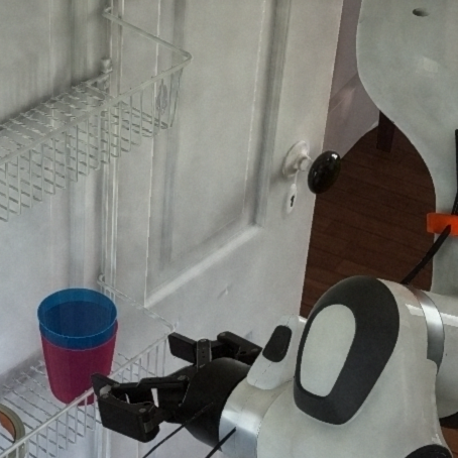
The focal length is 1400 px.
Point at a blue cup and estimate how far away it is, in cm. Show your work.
Position in the image: (71, 318)
Opposite edges: (38, 319), (116, 319)
Size in pixels = 116 - 38 = 78 px
Real size ≈ 7.6 cm
Distance from the camera = focal length · real size / size in pixels = 1400 · 7.6 / 78 = 136.4 cm
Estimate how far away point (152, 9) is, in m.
1.332
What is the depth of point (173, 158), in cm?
148.8
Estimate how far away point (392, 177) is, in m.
3.150
